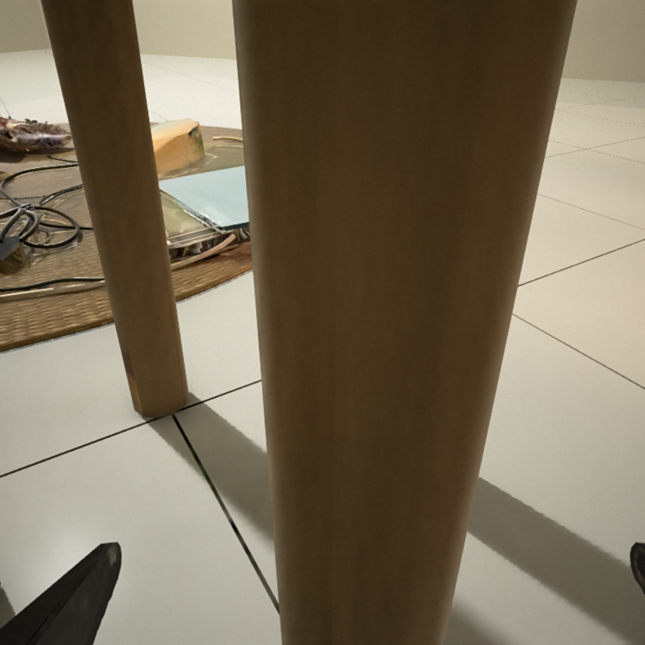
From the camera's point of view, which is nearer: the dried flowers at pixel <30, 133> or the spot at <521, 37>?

the spot at <521, 37>

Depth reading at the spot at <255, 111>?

8.2 centimetres

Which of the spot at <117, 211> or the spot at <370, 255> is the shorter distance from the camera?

the spot at <370, 255>

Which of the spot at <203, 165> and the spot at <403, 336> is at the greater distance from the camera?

the spot at <203, 165>

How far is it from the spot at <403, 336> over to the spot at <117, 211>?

33.6 centimetres

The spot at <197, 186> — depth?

91.8 centimetres

